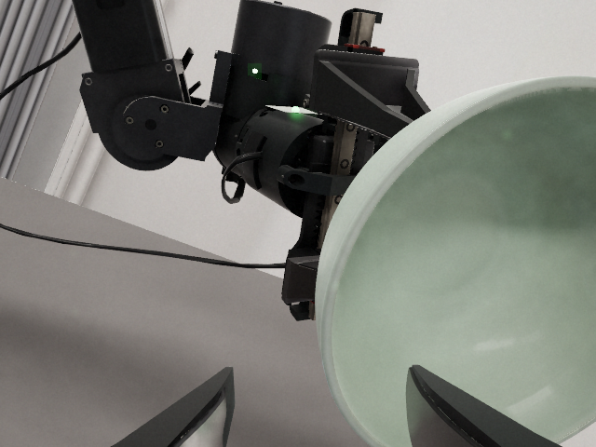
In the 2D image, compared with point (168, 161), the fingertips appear lower.
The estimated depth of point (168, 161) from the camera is 33.8 cm.
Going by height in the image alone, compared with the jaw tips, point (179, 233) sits higher.
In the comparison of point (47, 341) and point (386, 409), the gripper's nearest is point (386, 409).
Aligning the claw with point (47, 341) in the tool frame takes 21.5 cm left and 17.4 cm down.
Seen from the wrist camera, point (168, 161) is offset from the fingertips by 8.9 cm left.
